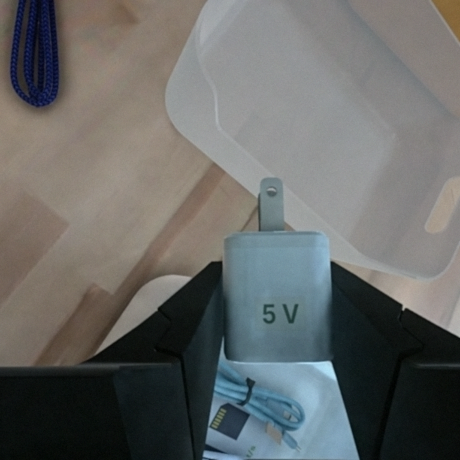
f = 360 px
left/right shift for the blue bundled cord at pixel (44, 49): Left: 11.3 cm
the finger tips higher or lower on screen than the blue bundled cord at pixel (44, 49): Lower
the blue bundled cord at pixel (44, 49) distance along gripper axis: 10.9 cm
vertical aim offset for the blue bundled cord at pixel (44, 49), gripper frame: Up: 6.9 cm
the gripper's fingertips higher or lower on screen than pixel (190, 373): Higher
